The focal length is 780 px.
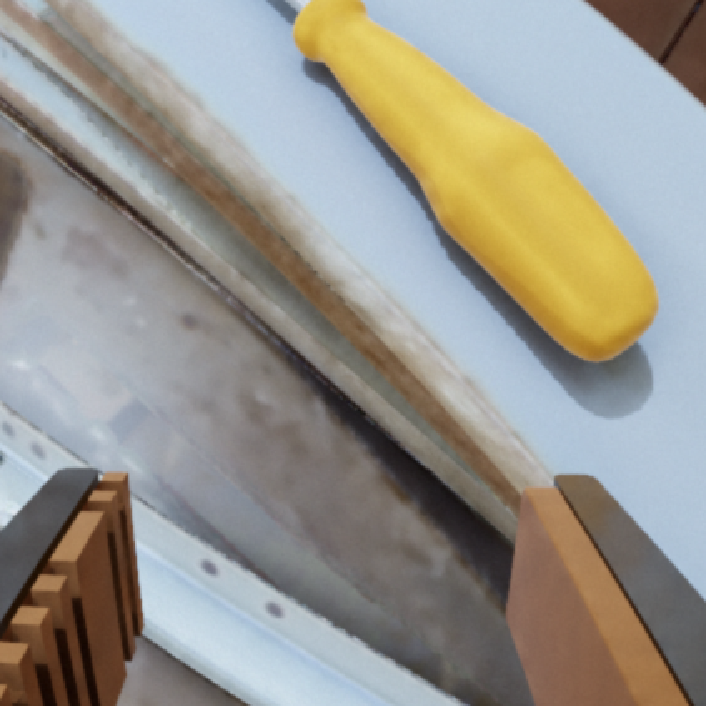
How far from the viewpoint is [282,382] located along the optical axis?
0.708ft

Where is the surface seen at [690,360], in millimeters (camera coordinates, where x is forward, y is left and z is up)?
(144, -66, 0)

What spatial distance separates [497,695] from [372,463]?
0.071 m

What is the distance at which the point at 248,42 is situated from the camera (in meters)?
0.162

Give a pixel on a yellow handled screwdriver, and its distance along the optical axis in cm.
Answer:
(550,228), 12.3 cm

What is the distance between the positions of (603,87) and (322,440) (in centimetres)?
11.6

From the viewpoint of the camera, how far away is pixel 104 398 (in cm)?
20.7

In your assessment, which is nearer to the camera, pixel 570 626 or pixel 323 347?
pixel 570 626

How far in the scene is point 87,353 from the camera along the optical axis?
212mm

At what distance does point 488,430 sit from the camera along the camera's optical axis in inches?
5.48

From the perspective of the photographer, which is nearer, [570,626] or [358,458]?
[570,626]

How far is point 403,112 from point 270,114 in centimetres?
3.1

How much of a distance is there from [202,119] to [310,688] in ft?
0.438

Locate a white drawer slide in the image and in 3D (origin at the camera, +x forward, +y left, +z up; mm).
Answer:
[342, 696], at (180, 2, -84)

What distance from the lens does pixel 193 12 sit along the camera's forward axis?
6.45 inches

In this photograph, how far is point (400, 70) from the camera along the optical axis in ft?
0.456

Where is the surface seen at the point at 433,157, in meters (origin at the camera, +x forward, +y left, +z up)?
(0.134, -0.014, 0.034)

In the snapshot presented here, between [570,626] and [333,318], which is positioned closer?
[570,626]

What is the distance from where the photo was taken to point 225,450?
0.206 m
